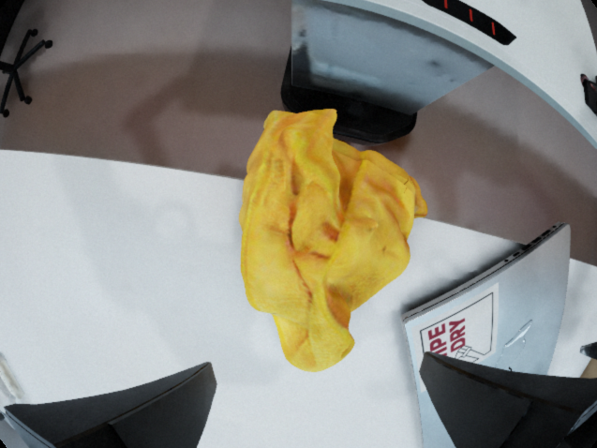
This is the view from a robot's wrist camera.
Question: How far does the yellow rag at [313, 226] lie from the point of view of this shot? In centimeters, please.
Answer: 12.5 cm

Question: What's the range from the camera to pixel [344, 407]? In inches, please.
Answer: 8.5 in

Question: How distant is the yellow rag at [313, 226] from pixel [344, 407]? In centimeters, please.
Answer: 21.5 cm

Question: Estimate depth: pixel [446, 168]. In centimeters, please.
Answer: 90.8 cm

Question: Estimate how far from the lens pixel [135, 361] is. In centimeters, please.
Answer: 20.4 cm

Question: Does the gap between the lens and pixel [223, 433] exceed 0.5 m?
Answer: Nope

